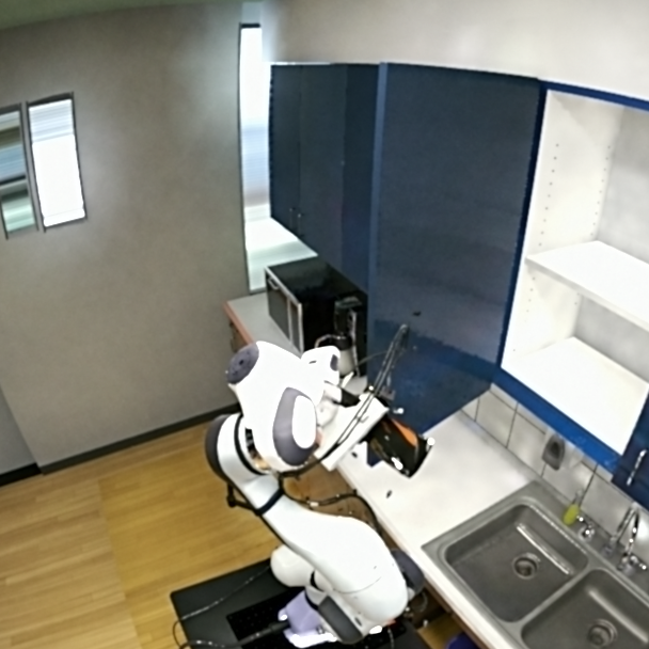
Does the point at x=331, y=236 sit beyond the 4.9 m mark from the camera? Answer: No.
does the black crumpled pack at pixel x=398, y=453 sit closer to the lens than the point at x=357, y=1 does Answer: Yes.
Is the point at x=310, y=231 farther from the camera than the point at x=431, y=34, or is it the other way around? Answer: point at x=310, y=231
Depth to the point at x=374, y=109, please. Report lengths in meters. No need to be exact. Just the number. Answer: 1.5
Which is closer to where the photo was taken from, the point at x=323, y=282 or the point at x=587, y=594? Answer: point at x=587, y=594
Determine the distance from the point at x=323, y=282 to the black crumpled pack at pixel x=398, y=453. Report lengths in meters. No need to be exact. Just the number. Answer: 1.7
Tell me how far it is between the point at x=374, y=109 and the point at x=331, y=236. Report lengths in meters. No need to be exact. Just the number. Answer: 0.6
